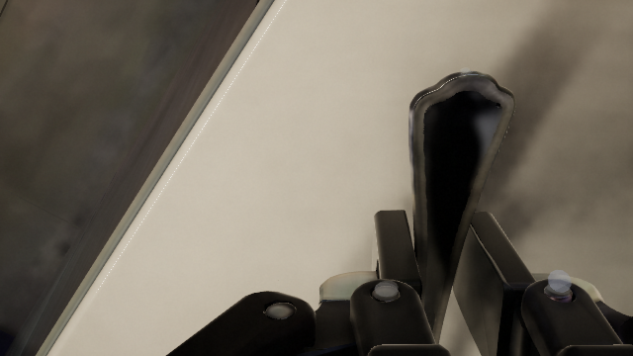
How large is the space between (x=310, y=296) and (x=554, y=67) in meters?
0.088

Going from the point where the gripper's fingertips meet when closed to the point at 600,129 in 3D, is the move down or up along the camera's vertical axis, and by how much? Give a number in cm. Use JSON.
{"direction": "up", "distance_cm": 2.8}

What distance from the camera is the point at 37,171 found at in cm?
114.7

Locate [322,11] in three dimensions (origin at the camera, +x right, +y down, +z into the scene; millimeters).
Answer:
(1, -38, 168)

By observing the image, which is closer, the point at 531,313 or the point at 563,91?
the point at 531,313

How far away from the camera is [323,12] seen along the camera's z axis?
0.168m

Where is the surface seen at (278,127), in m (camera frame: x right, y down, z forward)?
(-0.009, -0.013, 0.181)

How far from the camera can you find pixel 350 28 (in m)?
0.170

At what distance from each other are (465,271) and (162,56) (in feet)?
3.140

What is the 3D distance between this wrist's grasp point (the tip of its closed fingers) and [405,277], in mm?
37

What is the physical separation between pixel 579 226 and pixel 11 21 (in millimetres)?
1008

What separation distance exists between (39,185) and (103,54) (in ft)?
0.818

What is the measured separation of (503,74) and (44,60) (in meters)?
1.003

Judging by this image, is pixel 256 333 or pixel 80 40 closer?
pixel 256 333

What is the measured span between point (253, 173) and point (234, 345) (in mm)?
81

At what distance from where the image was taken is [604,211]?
0.193 metres

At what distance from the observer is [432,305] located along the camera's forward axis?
16.9 cm

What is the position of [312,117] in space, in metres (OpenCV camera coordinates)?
(-0.001, -0.015, 0.180)

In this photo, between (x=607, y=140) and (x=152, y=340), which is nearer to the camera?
(x=607, y=140)

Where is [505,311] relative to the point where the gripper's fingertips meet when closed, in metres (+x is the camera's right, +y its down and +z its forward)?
(0.009, 0.009, -0.036)

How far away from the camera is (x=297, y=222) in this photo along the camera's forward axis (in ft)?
0.636

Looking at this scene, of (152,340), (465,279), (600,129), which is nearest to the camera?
(465,279)

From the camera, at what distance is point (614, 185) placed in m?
0.189

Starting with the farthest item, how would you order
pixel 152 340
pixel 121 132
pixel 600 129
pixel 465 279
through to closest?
pixel 121 132
pixel 152 340
pixel 600 129
pixel 465 279

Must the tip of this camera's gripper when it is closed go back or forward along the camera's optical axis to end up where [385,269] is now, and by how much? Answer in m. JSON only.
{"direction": "back", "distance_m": 0.032}

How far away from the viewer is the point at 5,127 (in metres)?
1.112

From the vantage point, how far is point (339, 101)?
178 mm
